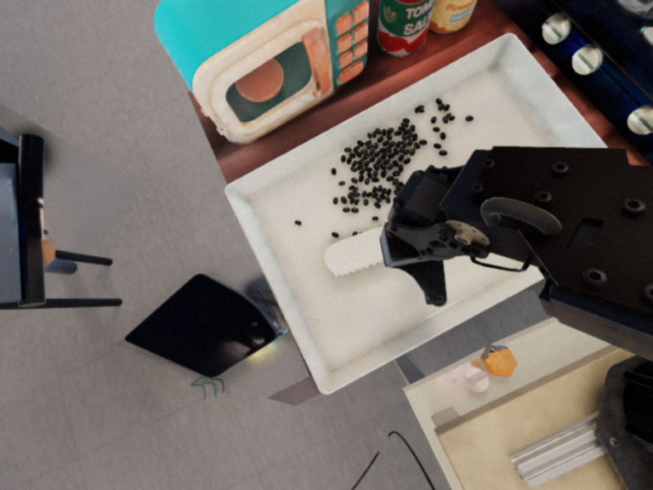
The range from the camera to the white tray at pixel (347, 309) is 33 centimeters.
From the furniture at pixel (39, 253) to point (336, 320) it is 58 centimeters.
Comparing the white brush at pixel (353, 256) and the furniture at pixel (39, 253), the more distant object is the furniture.
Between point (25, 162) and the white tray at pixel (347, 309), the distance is 67 centimeters.
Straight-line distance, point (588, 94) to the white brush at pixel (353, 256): 34 centimeters.
